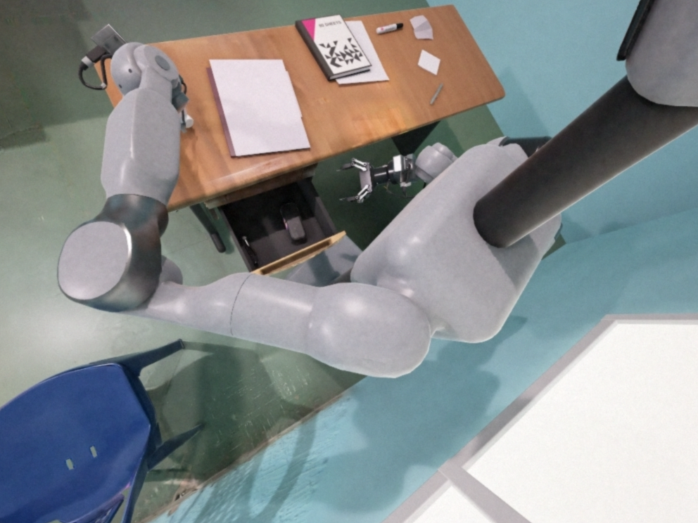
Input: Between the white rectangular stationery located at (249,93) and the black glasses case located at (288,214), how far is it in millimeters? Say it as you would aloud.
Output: Three hundred ninety millimetres.
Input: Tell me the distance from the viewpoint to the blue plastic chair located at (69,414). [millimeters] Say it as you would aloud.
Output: Seven hundred sixty-six millimetres.
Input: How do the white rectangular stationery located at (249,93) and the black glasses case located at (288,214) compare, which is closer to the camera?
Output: The white rectangular stationery.
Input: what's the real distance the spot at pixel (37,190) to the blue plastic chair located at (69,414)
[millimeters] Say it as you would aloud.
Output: One thousand seventy-nine millimetres.
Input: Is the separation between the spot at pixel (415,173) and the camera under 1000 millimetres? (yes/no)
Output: Yes.
